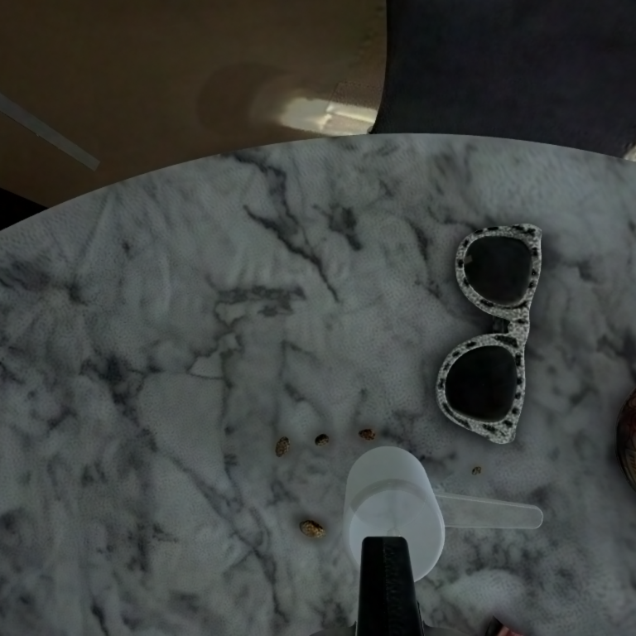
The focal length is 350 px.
Lateral offset, tool tip to the translucent plastic scoop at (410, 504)?

right by 0.6 inches

Lateral offset, tool tip to the sunglasses at (472, 402)?

right by 2.0 inches

Lateral offset, tool tip to point (352, 351)?

left by 0.5 inches

Lateral offset, tool tip to point (440, 350)?

right by 1.5 inches

Lateral offset, tool tip to point (63, 578)?

left by 6.8 inches

In the gripper frame, how far must I translate up or down so I'm aligned with the sunglasses at (472, 402)?

up by 1.0 inches

From the end effector's own viewpoint, up or down to point at point (440, 350)?

up

How far back from the lens is the sunglasses at (472, 402)?

7.3 inches

